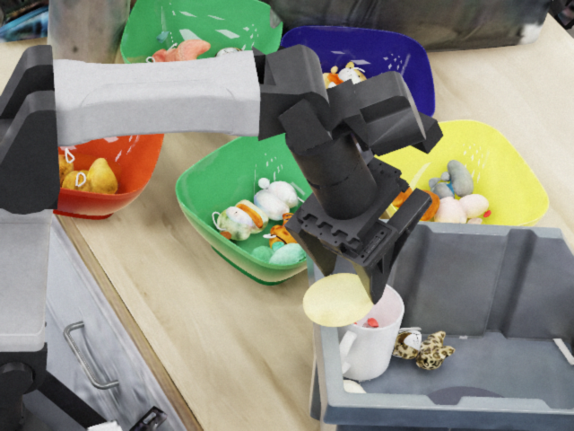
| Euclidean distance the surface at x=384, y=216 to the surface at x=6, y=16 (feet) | 1.9 |
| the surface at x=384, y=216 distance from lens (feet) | 7.2 |
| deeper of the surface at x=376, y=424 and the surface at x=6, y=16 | surface at x=6, y=16 |
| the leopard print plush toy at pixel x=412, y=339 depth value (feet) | 6.5 |
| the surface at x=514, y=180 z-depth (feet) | 7.2 |
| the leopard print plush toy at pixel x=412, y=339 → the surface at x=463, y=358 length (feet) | 0.3 |
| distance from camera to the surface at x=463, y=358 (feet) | 6.7 |
